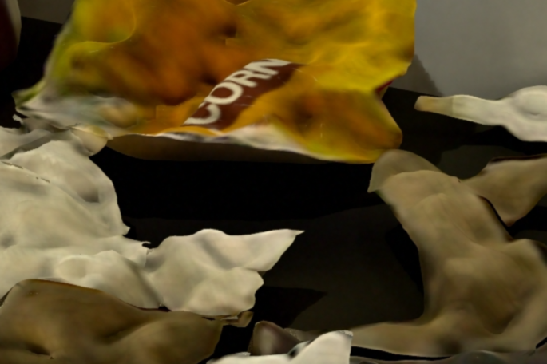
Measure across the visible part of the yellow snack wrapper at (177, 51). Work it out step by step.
Real size ≈ 10.9 cm
Opposite edges: (48, 51), (414, 51)
Apparent size = 414 - 48 = 366 px
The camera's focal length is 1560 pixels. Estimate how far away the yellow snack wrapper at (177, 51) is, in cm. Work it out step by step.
Depth = focal length · real size / apparent size = 1560 · 10.9 / 366 = 46.5 cm
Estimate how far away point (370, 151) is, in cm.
44.7
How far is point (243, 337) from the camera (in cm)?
37.9
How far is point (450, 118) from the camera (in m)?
0.508
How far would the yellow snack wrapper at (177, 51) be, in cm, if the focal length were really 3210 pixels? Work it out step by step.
Depth = focal length · real size / apparent size = 3210 · 10.9 / 366 = 95.6 cm
